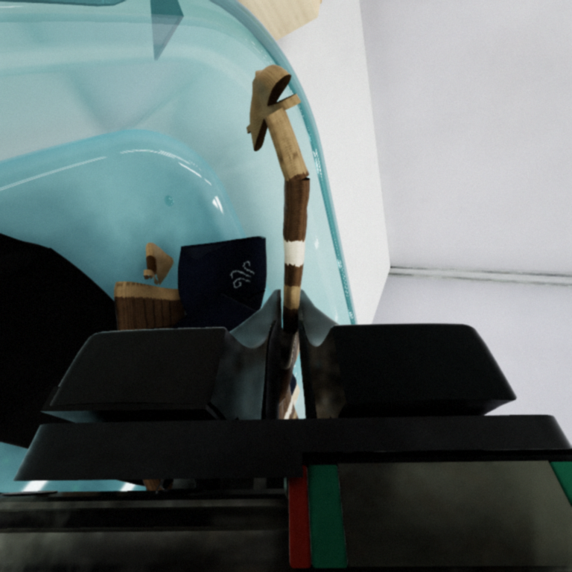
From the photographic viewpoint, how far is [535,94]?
1.299 feet

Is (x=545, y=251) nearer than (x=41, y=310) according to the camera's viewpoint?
No

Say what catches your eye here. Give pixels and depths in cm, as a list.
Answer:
- brown striped sock (295,201): 8.8 cm
- navy sock (198,277): 16.1 cm

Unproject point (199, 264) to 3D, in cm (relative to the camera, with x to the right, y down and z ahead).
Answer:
(-5.5, -1.4, 16.2)

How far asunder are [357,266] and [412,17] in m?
0.400

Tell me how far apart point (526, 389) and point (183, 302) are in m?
0.634

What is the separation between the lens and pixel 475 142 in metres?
0.472

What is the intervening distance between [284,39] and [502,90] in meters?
0.394

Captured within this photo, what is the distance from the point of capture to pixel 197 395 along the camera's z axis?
2.9cm

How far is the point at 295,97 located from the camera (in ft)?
0.263

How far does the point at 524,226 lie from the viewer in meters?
0.538

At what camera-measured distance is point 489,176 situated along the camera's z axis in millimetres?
501

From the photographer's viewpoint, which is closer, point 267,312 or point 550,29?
point 267,312

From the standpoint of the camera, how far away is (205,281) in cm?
16.5

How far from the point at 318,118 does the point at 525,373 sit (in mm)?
600

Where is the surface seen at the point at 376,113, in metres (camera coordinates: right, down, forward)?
(0.183, -0.349, 0.507)

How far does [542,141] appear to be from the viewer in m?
0.431
